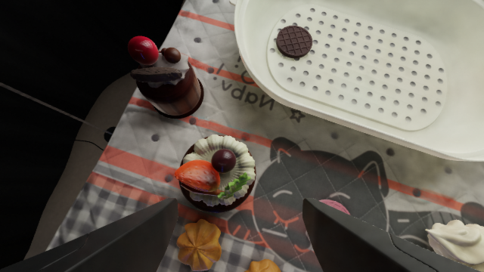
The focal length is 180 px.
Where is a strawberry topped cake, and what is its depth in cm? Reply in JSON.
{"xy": [210, 164], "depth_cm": 13.1}
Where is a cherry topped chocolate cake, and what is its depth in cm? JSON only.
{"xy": [178, 98], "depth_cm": 16.8}
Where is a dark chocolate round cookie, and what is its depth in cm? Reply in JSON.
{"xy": [298, 40], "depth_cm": 22.0}
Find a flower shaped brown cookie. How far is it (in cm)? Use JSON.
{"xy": [199, 251], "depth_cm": 16.0}
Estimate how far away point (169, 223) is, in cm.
7.3
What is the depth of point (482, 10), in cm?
20.2
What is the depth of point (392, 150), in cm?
20.1
